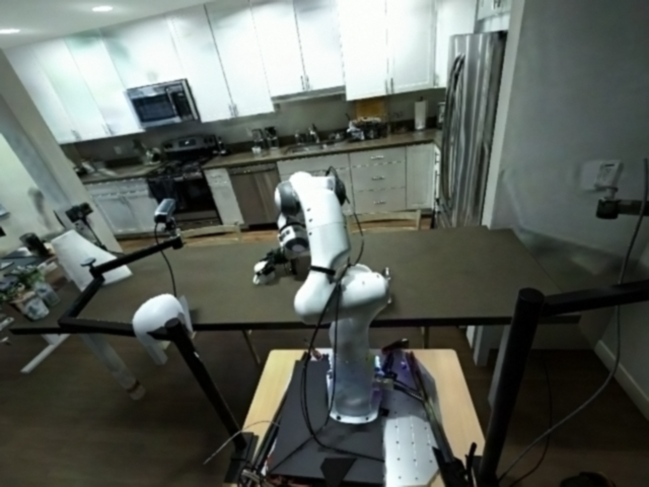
**Question:** From where this photo was taken, how far away is the point at (112, 354)? Reply in plain English.
**Answer:** In camera coordinates, the point at (112, 354) has a depth of 1.84 m.

**Question:** So is the point at (437, 234) further from the camera than 2 m, would you say? True or false?
**Answer:** false

**Question:** For this image, is the point at (508, 308) less than 0.6 m away from the camera? True or false?
**Answer:** false

**Question:** When you look at this photo, can you tell me which of the two, the point at (585, 482) or the point at (228, 381), is positioned farther away from the camera that took it? Reply in plain English.
**Answer:** For the point at (585, 482) versus the point at (228, 381), the deeper object is the point at (228, 381).

**Question:** camera to the point at (531, 372) distance pls
Reply in plain English.
**Answer:** The distance between the lens and the point at (531, 372) is 1.79 m.

**Question:** is the camera less than 0.95 m away from the point at (453, 182)
True or false?
**Answer:** false

